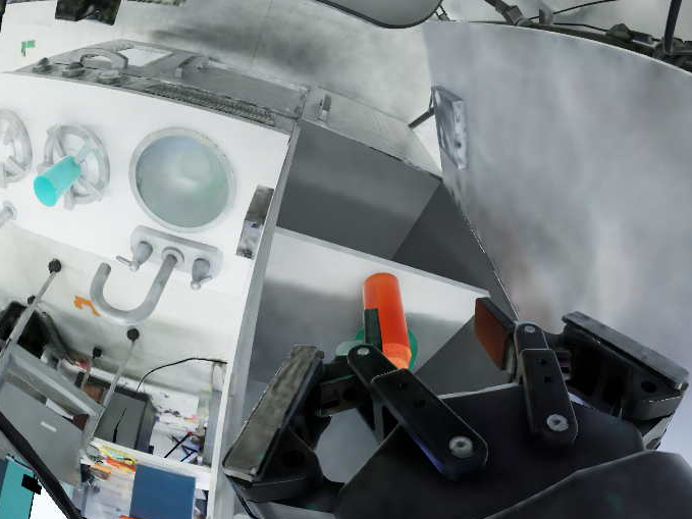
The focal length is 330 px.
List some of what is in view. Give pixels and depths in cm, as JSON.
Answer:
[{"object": "faucet spout", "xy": [158, 288], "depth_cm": 39.8}, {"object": "blue box", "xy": [172, 492], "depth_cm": 98.9}, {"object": "faucet handle", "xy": [200, 263], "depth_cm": 45.6}, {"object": "teal cup", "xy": [53, 190], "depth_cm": 32.3}, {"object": "toy sink bowl", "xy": [188, 161], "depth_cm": 44.0}]

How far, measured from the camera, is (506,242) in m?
0.289

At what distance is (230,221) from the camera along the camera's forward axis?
44.6 centimetres

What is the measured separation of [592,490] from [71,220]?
2.099 ft

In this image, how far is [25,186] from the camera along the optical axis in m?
0.358

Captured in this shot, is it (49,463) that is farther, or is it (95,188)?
(49,463)

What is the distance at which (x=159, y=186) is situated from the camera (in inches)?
17.13

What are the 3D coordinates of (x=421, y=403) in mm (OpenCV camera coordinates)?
(20, 38, 79)

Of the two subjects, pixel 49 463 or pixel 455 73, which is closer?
pixel 455 73

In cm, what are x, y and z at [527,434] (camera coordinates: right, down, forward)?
(4.6, 4.5, 6.6)

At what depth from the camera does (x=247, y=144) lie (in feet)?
1.225

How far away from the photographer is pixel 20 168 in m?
0.314

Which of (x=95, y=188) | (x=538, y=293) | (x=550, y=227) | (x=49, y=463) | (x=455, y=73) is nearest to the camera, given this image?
(x=550, y=227)

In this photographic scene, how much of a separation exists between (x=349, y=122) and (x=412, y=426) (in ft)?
1.754

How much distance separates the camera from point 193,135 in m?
0.354

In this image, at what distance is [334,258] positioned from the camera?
287 millimetres

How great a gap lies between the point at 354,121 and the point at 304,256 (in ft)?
1.189

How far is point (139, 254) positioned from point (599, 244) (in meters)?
0.526
